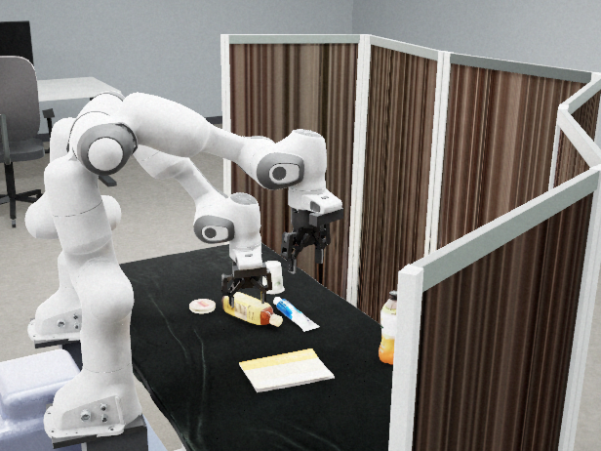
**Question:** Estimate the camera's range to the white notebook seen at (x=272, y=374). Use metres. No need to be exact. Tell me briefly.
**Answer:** In this image, the depth of the white notebook seen at (x=272, y=374) is roughly 2.1m.

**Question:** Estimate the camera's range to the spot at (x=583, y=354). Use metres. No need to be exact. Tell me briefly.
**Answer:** In this image, the depth of the spot at (x=583, y=354) is roughly 1.3m.

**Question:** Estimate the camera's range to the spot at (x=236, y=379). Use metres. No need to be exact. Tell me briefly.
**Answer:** In this image, the depth of the spot at (x=236, y=379) is roughly 2.1m.

